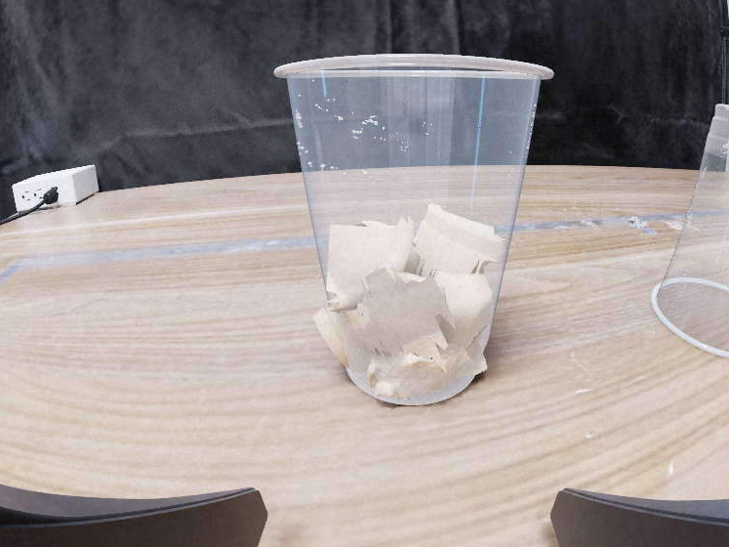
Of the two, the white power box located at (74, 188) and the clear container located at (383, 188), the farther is the white power box.
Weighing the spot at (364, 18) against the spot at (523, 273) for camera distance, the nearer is the spot at (523, 273).
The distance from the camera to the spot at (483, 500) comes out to 4.3 in.
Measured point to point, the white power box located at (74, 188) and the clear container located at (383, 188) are 22.3 in apart.
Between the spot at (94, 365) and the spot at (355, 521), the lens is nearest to the spot at (355, 521).
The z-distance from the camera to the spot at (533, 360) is 6.6 in.
